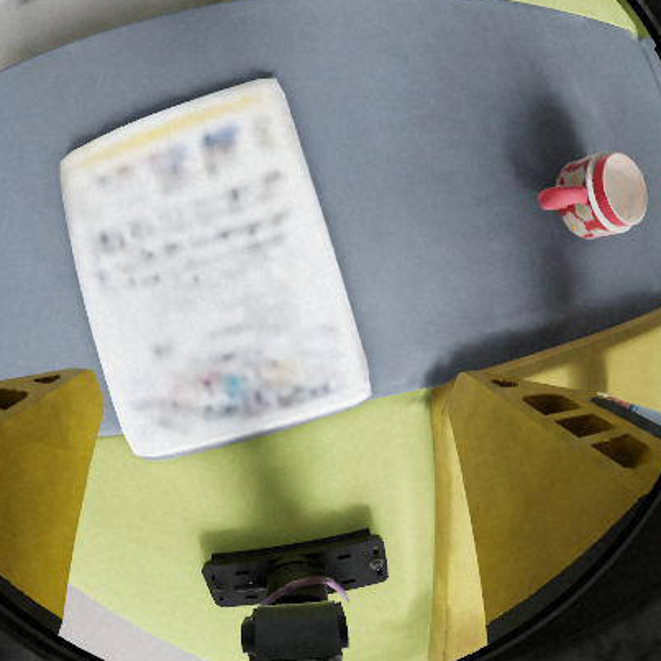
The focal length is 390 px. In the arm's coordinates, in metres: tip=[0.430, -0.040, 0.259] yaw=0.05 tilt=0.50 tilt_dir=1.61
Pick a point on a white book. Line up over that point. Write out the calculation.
White book: pixel (217, 341)
Where the gripper would land: (279, 317)
Offset right in the image: about -0.057 m
Offset up in the image: about -0.022 m
Image right, in the arm's axes = (cos(yaw), sin(yaw)) = (cos(0.05), sin(0.05)) = (0.999, 0.050)
Image up, in the arm's axes = (-sin(yaw), cos(yaw)) = (-0.050, 0.999)
Move = offset right * image right + offset up * image up = -0.057 * (0.999, 0.050) + (-0.022) * (-0.050, 0.999) = (-0.056, -0.025) m
Goal = tip + move = (0.430, -0.040) + (-0.056, -0.025) = (0.374, -0.065) m
Distance to move = sqrt((-0.056)^2 + (-0.025)^2) = 0.061 m
Lined up before moving (within 0.02 m)? 0.061 >= 0.02, so no
